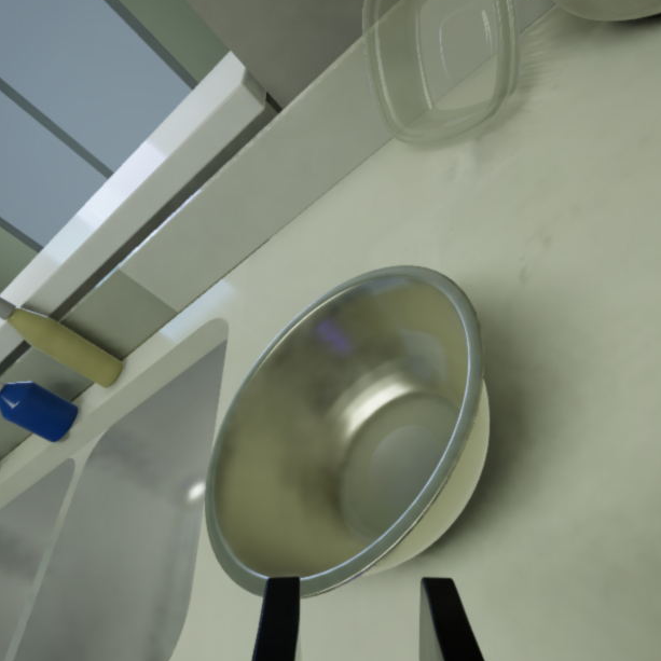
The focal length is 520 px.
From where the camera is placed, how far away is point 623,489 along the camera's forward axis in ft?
0.79

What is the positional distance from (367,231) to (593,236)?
25.2cm

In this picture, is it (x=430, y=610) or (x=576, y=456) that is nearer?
(x=430, y=610)

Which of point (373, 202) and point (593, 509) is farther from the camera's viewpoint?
point (373, 202)

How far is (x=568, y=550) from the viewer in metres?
0.24

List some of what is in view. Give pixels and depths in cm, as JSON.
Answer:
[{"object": "bowl", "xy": [349, 470], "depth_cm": 36.3}, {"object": "yellow bottle", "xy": [57, 334], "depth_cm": 76.2}]

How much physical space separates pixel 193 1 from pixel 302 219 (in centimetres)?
26.8

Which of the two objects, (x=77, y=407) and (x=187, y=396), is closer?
(x=187, y=396)

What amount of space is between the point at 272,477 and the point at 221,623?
11.0cm

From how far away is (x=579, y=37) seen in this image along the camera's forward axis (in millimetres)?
493

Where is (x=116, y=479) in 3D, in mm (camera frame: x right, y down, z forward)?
(-344, 239, 841)

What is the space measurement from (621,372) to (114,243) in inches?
25.12

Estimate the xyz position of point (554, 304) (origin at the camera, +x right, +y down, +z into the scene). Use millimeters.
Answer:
(141, -16, 330)

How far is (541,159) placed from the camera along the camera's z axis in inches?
16.70

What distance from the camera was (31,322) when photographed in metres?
0.74

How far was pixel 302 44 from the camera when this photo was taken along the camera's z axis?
1.948 ft

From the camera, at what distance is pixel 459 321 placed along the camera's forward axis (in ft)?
0.88

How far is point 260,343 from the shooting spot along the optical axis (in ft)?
1.86
